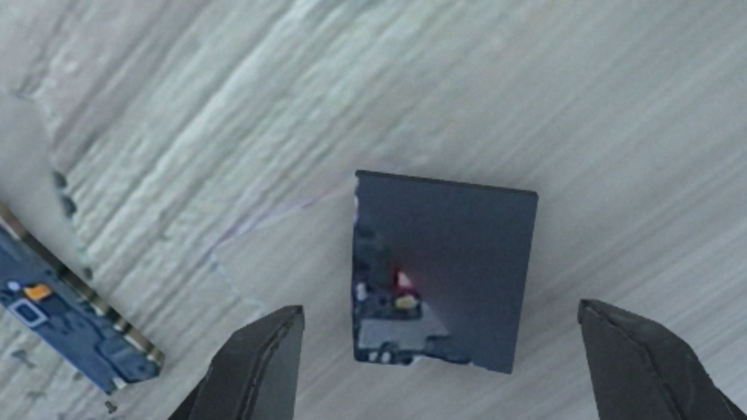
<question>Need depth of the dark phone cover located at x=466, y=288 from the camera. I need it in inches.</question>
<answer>6 inches.</answer>
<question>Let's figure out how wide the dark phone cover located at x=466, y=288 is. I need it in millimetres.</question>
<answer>44 millimetres.</answer>
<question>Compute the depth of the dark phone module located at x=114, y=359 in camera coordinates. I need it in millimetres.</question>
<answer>156 millimetres.</answer>
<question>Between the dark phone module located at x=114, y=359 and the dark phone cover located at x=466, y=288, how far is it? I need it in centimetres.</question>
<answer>10 centimetres.</answer>
